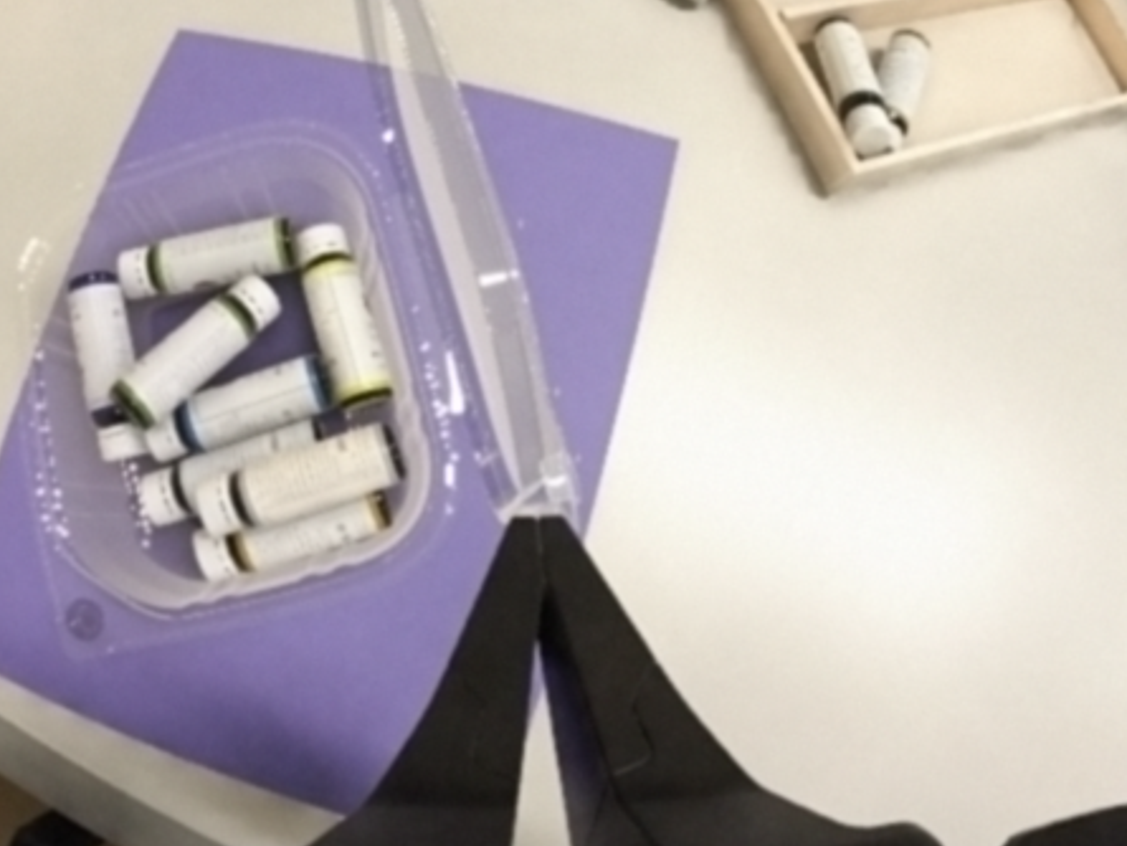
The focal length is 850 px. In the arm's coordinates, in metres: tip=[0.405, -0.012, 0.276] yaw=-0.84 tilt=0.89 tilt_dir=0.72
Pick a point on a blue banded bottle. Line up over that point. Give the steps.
Blue banded bottle: at (100, 322)
Spot straight below the gripper: (489, 555)
Offset right in the picture: about -0.159 m
Offset up in the picture: about 0.089 m
Picture right, in the arm's axes = (cos(yaw), sin(yaw)) = (cos(-0.84), sin(-0.84)) = (0.667, -0.745)
Picture up, in the arm's axes = (-sin(yaw), cos(yaw)) = (0.745, 0.667)
Move = offset right * picture right + offset up * picture up = -0.159 * (0.667, -0.745) + 0.089 * (0.745, 0.667) = (-0.040, 0.178) m
Goal = tip + move = (0.405, -0.012) + (-0.040, 0.178) = (0.365, 0.166) m
Distance to move = sqrt((-0.040)^2 + 0.178^2) = 0.182 m
Lined up already (within 0.02 m)? 0.182 >= 0.02, so no
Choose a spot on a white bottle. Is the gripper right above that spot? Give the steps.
White bottle: at (837, 46)
Spot straight below the gripper: (489, 555)
Offset right in the picture: about 0.172 m
Offset up in the picture: about 0.232 m
Picture right, in the arm's axes = (cos(yaw), sin(yaw)) = (cos(-0.84), sin(-0.84)) = (0.667, -0.745)
Picture up, in the arm's axes = (-sin(yaw), cos(yaw)) = (0.745, 0.667)
Move = offset right * picture right + offset up * picture up = 0.172 * (0.667, -0.745) + 0.232 * (0.745, 0.667) = (0.288, 0.027) m
Goal = tip + move = (0.405, -0.012) + (0.288, 0.027) = (0.693, 0.015) m
Distance to move = sqrt(0.288^2 + 0.027^2) = 0.289 m
Lined up (within 0.02 m)? 0.289 >= 0.02, so no
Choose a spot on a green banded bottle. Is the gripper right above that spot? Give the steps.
Green banded bottle: at (201, 272)
Spot straight below the gripper: (489, 555)
Offset right in the picture: about -0.120 m
Offset up in the picture: about 0.115 m
Picture right, in the arm's axes = (cos(yaw), sin(yaw)) = (cos(-0.84), sin(-0.84)) = (0.667, -0.745)
Picture up, in the arm's axes = (-sin(yaw), cos(yaw)) = (0.745, 0.667)
Move = offset right * picture right + offset up * picture up = -0.120 * (0.667, -0.745) + 0.115 * (0.745, 0.667) = (0.006, 0.166) m
Goal = tip + move = (0.405, -0.012) + (0.006, 0.166) = (0.411, 0.154) m
Distance to move = sqrt(0.006^2 + 0.166^2) = 0.166 m
Lined up (within 0.02 m)? 0.166 >= 0.02, so no
